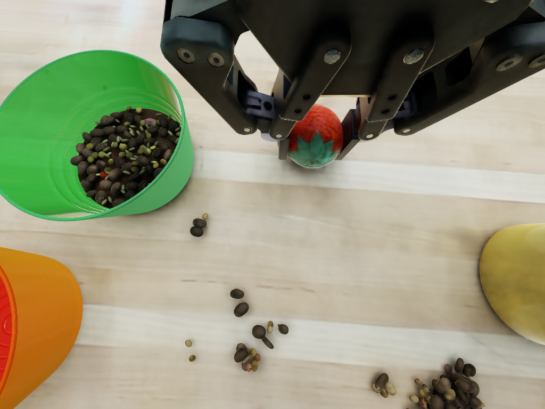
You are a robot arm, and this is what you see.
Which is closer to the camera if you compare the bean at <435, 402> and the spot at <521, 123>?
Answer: the bean at <435, 402>
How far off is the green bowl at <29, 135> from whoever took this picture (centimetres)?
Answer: 13.4 centimetres
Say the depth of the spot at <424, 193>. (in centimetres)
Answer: 16.7 centimetres
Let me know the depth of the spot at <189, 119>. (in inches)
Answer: 7.1 inches
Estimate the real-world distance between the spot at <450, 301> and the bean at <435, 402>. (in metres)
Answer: 0.067 metres
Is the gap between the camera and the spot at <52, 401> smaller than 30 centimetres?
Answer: yep
